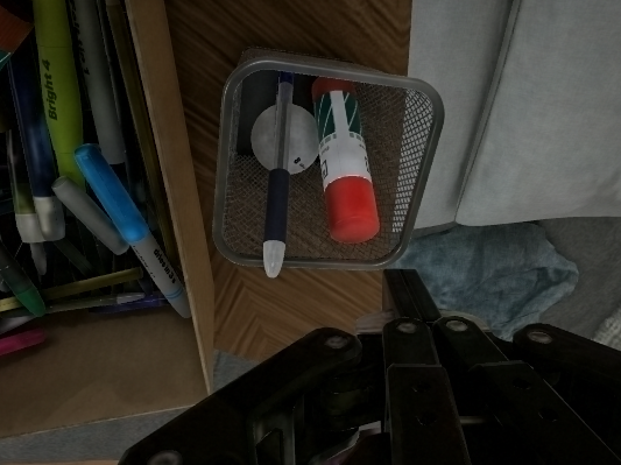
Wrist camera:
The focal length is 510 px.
| sensor-to-dark blue pen seen at x=279, y=191 distance | 253 mm |
| sensor-to-point x=196, y=235 distance | 296 mm |
| sensor-to-point x=341, y=44 distance | 311 mm |
| sensor-to-wire basket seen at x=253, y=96 distance | 313 mm |
| sensor-to-marker seen at x=174, y=295 distance | 310 mm |
| sensor-to-point x=108, y=411 distance | 282 mm |
